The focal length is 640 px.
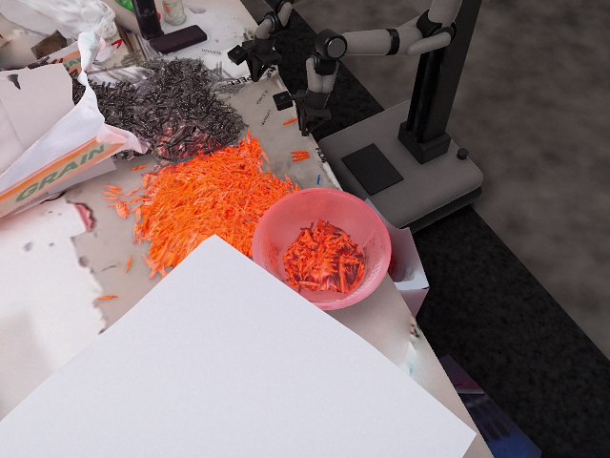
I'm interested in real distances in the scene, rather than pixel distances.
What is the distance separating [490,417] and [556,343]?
0.62 m

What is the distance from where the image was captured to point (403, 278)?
177.7 cm

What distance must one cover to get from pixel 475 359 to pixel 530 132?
109.5 cm

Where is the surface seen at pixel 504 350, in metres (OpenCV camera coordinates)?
(0.686, 0.418, 2.195)

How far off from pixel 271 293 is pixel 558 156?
208.2 cm

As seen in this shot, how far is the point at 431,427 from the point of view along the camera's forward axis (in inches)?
33.09

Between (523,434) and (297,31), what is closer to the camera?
(523,434)

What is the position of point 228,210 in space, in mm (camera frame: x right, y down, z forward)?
(-187, -45, 1558)

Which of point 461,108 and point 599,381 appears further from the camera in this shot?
point 461,108

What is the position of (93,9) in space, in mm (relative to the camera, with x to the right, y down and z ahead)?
(-626, -652, 1896)

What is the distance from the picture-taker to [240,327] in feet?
3.01

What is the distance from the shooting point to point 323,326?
3.011 feet

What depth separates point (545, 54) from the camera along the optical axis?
3001 millimetres

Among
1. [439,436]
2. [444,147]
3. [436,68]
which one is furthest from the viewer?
[444,147]

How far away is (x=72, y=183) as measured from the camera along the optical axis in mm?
1658

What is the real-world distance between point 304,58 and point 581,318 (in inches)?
64.67

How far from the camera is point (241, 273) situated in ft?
3.16

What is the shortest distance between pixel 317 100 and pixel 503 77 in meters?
1.62

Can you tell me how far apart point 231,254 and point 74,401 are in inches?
11.86

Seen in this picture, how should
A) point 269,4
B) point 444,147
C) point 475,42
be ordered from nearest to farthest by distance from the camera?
point 269,4
point 444,147
point 475,42

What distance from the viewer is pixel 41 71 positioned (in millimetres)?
1587

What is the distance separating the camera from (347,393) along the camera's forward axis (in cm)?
86.5

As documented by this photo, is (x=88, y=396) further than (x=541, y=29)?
No
